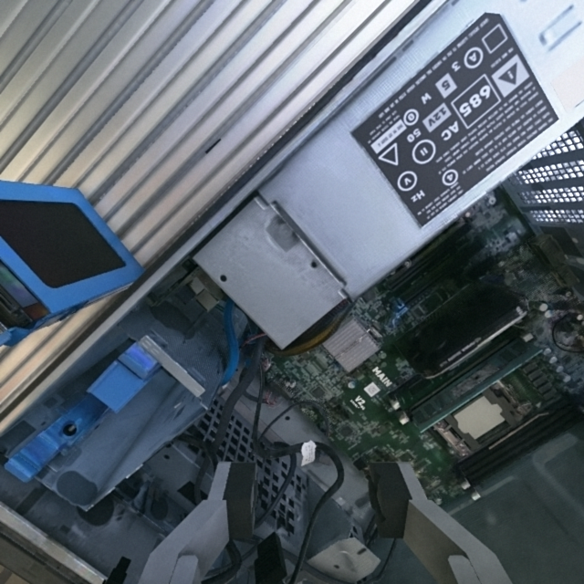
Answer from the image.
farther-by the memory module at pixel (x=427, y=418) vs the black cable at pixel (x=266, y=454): 87 millimetres
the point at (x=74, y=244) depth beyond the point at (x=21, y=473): 76 millimetres
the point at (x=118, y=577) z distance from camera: 143 millimetres
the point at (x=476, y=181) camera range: 124 millimetres
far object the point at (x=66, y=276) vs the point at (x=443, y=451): The point at (x=443, y=451)
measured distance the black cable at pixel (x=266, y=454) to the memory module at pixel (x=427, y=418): 177 millimetres
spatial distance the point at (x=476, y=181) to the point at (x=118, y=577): 247 millimetres
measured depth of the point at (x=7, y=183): 218 millimetres
